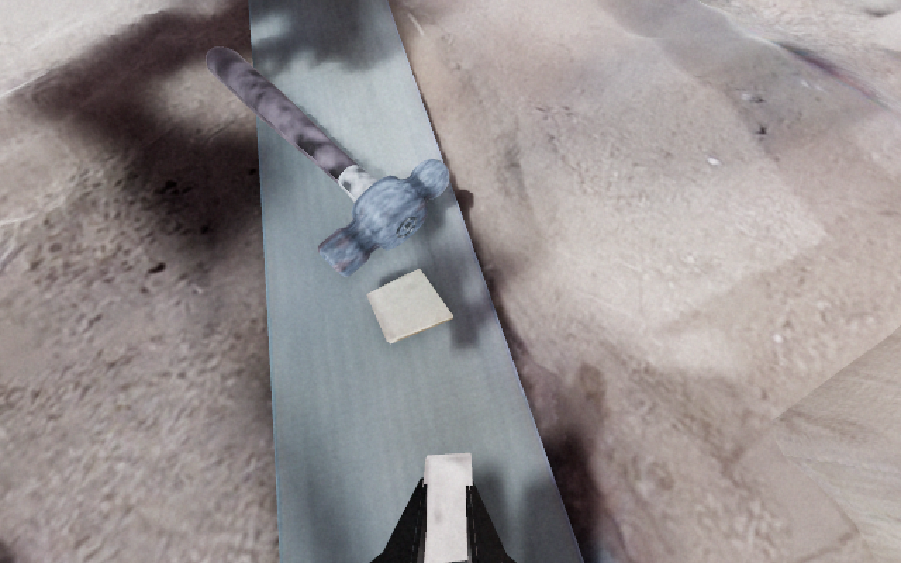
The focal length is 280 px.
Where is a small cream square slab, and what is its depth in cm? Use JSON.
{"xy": [418, 308], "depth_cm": 15.9}
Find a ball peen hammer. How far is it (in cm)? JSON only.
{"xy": [387, 225], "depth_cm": 15.8}
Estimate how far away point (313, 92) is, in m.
0.24
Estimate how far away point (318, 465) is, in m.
0.14
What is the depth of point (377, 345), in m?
0.16
